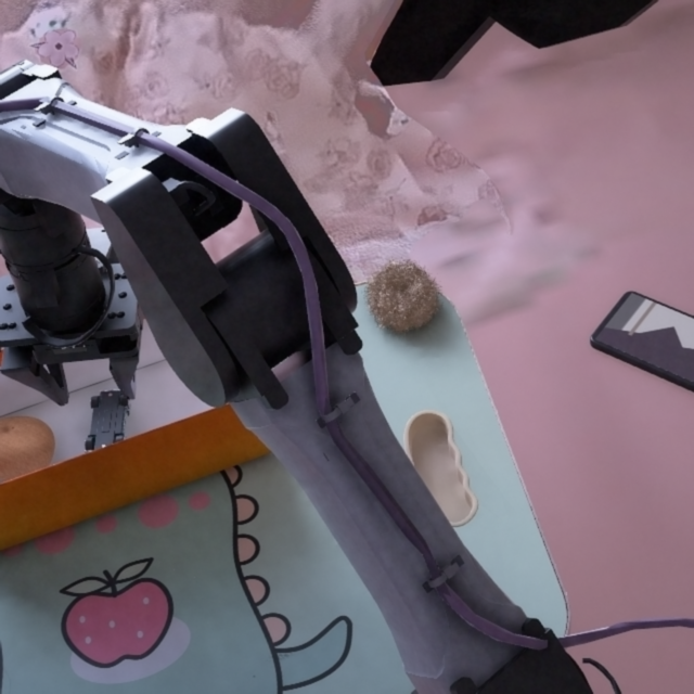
camera-to-phone @ column 632, row 337 distance	1.418 m
the fuzzy brown ball @ column 411, row 305 depth	1.262 m
camera range to the spot at column 121, row 249	0.803 m
camera-to-spot at column 537, row 666 distance	0.850 m
the spot at column 328, row 683 z distance from camera	1.067 m
